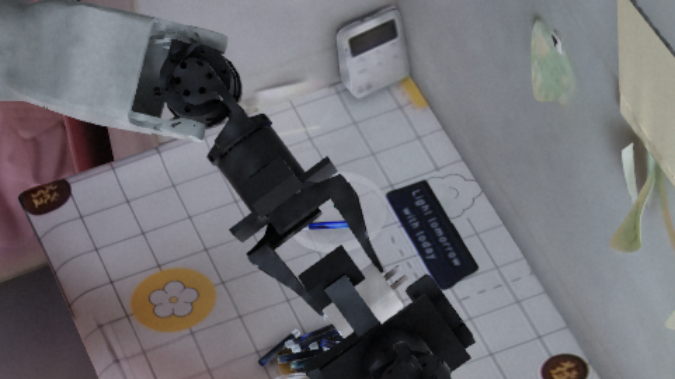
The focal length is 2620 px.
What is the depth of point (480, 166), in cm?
254.1
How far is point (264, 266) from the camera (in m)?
2.177
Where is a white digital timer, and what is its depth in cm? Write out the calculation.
Pixel: (365, 59)
Edges: (339, 60), (405, 47)
Size in pixels = √((405 - 339)² + (60 - 47)²) = 67 px
Actual size ≈ 7.1 cm
Distance from the camera = focal length · actual size / size in pixels = 2620 · 7.1 / 67 = 277.6 cm
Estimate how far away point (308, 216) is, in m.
2.218
